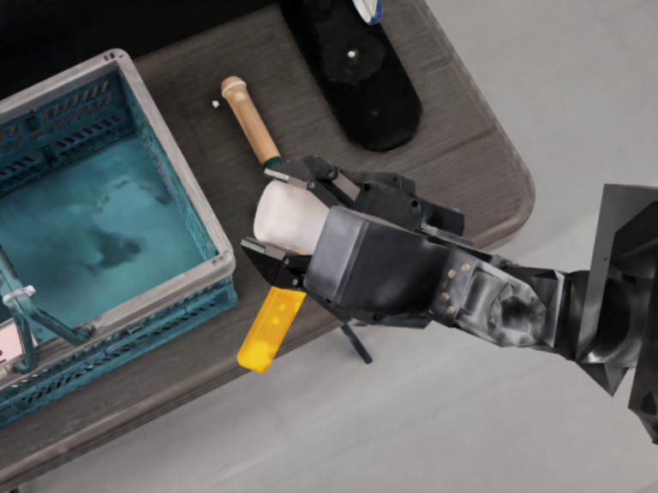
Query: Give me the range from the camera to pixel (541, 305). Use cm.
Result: As far as I can tell, pixel (541, 305) is 57 centimetres from the camera.
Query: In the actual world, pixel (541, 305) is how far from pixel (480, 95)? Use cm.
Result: Between pixel (541, 305) and pixel (480, 95), the distance is 52 centimetres.
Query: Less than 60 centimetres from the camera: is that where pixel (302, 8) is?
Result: No
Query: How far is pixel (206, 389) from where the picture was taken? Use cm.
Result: The picture puts pixel (206, 389) at a depth of 99 centimetres.
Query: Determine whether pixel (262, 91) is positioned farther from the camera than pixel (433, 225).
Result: Yes
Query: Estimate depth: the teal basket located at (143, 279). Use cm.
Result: In camera coordinates, the teal basket located at (143, 279) has a depth of 99 centimetres.
